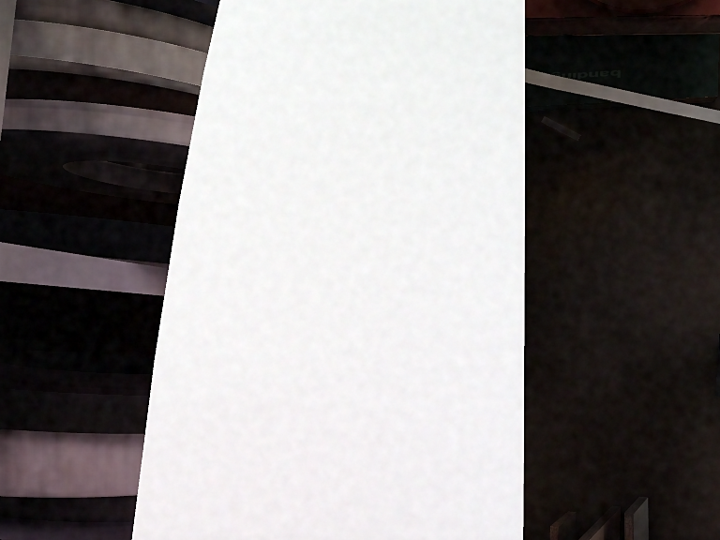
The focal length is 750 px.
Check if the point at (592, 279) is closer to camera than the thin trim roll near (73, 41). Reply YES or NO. NO
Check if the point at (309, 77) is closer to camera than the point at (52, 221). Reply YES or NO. YES
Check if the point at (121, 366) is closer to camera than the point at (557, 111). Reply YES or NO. YES
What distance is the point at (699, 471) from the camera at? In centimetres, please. 168.3 centimeters
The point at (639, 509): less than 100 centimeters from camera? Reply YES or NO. NO
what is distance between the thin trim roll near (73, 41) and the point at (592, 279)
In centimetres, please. 150.2 centimeters
